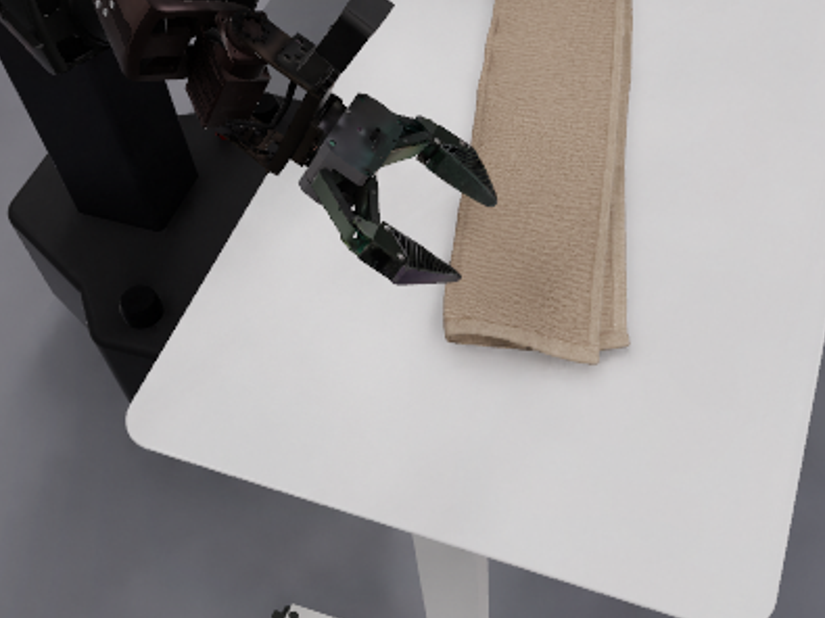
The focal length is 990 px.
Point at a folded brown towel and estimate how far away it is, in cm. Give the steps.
Location: (546, 42)
Opposite edges: (474, 119), (626, 120)
Span in the image = sqrt((626 - 474)^2 + (120 - 119)^2) = 152 px
True span ≈ 16.7 cm
Depth = focal length * true span / span in the image = 990 * 16.7 / 152 = 108.8 cm
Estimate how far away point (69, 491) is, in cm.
180.7
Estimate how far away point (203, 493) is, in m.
1.779
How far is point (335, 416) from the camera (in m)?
0.923
